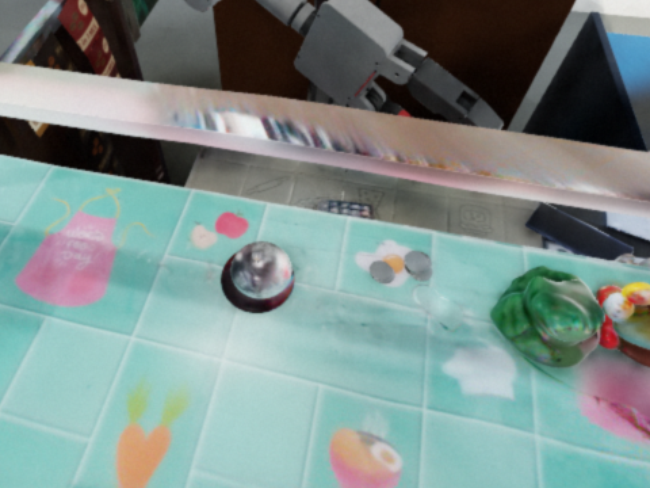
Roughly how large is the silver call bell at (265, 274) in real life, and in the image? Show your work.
True span: about 8.0 cm
Opposite edges: (224, 295), (290, 262)
Span in pixels = sqrt((290 - 224)^2 + (295 - 262)^2) = 74 px
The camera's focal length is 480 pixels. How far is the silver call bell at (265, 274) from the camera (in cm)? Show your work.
Depth = focal length * true span / span in pixels = 480 * 8.0 / 74 = 51.9 cm
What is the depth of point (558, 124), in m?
1.544
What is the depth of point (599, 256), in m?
0.804
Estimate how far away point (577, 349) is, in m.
0.447
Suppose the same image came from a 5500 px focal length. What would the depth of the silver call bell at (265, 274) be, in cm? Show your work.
Depth = focal length * true span / span in pixels = 5500 * 8.0 / 74 = 594.6 cm
